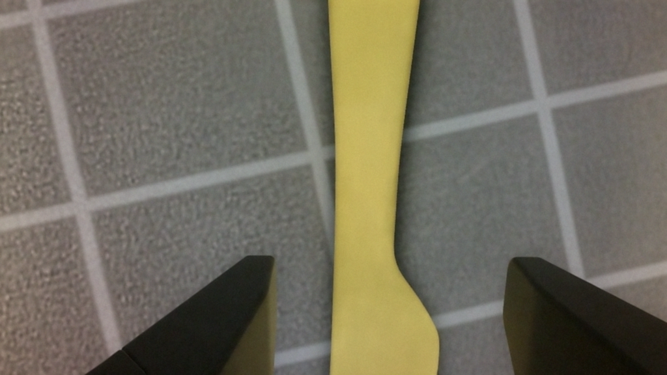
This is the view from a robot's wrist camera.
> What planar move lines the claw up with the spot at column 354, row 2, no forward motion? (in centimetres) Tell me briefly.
Correction is 0.3 centimeters left and 3.2 centimeters up.
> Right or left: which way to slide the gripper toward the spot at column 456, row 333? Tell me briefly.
Easy: right.
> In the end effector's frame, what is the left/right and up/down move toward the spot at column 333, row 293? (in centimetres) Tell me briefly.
Correction is 0.8 centimeters left and 2.3 centimeters down.
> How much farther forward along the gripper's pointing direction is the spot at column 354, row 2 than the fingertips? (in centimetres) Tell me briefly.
The spot at column 354, row 2 is 5.5 centimeters ahead.
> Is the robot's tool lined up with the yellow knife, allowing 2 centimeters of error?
No.
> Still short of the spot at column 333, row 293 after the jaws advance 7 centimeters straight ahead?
No.
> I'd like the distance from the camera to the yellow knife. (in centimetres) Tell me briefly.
15.5 centimeters from the camera.
